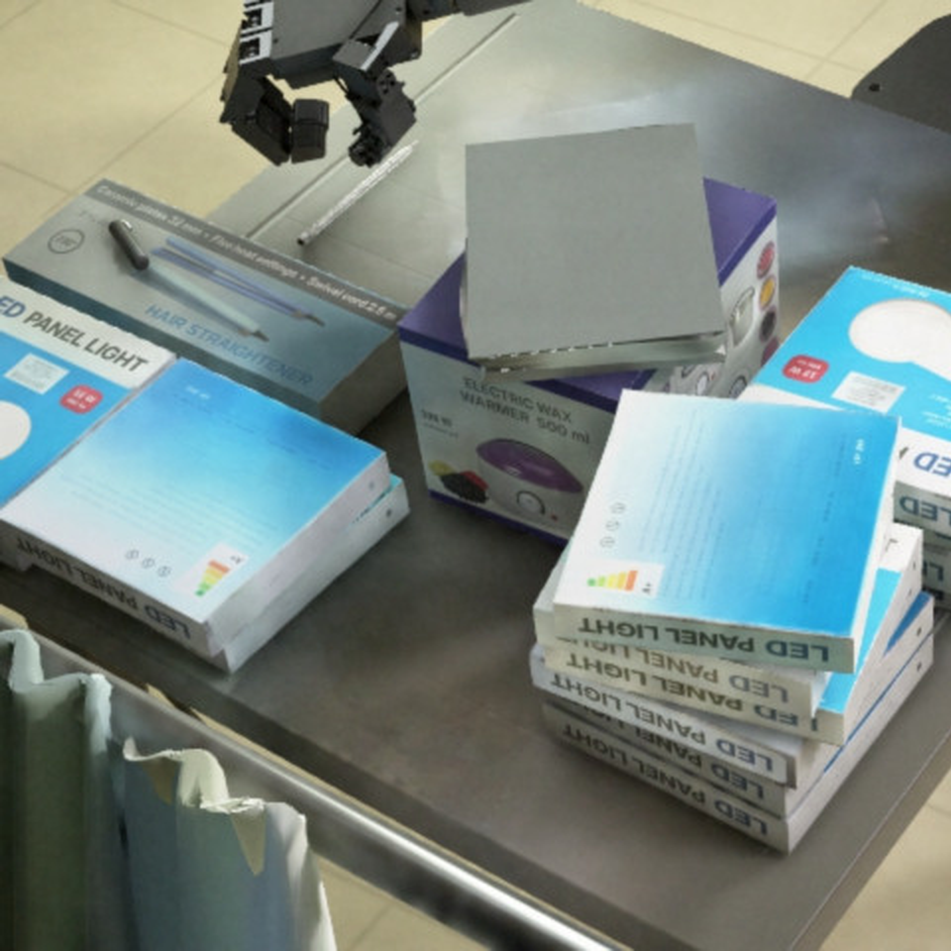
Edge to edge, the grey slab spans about 15 centimetres.
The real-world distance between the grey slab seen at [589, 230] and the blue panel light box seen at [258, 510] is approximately 27 centimetres.
